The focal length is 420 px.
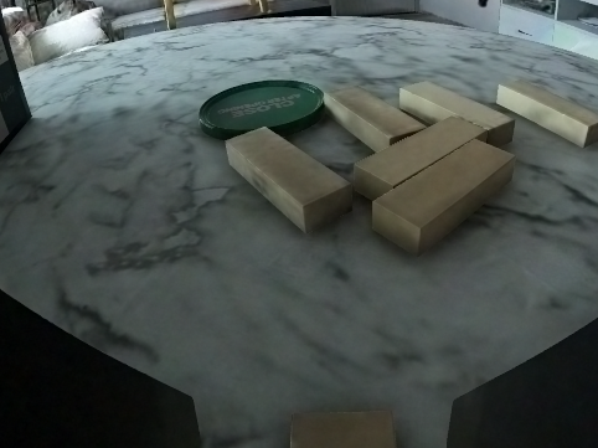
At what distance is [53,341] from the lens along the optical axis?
0.118 feet

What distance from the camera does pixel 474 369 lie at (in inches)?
4.60

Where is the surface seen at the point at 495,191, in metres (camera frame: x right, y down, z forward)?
(0.090, -0.014, 0.180)

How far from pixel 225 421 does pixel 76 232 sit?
12.7cm

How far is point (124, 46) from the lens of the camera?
508 mm

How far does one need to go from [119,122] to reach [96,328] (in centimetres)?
19.6

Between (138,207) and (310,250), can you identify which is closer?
(310,250)

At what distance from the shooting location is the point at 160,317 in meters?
0.146

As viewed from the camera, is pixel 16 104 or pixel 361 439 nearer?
pixel 361 439

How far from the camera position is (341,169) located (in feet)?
0.696

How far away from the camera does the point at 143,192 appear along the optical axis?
212 mm

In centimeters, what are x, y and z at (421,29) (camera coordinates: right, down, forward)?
(14.0, -22.4, 43.9)

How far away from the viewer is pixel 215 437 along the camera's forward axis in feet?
0.359

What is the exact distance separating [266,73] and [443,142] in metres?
0.198

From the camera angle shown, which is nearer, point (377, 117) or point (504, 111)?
point (377, 117)

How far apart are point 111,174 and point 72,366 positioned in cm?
21.6

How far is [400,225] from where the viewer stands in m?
0.156

